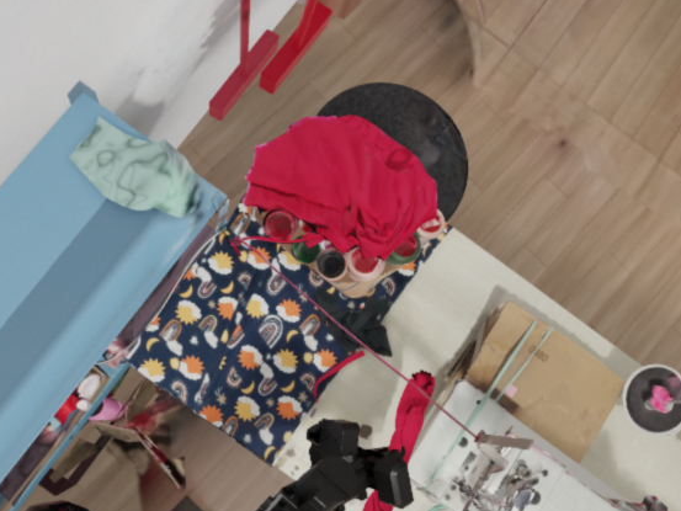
Q: When you look at this picture and think about how far things are from the camera, which would you say is nearer, the red fabric garment near x=409, y=400 or point x=514, y=324?
A: the red fabric garment near x=409, y=400
Q: When you look at this picture and think about how far things are from the camera, which would you say is nearer, the red pole near x=315, y=20 or point x=323, y=186?
A: point x=323, y=186
Q: When you look at this picture and think about how far things are from the camera, which would you say is nearer, the red broom near x=269, y=43 or the mint fabric near x=159, y=170?
A: the mint fabric
Q: When you look at this picture and think about how far things are from the camera, which would you say is nearer, point x=455, y=494 or point x=307, y=22?
A: point x=455, y=494
Q: Can you tell how far point x=372, y=253 is from the camera? In meters, please.
A: 1.38m
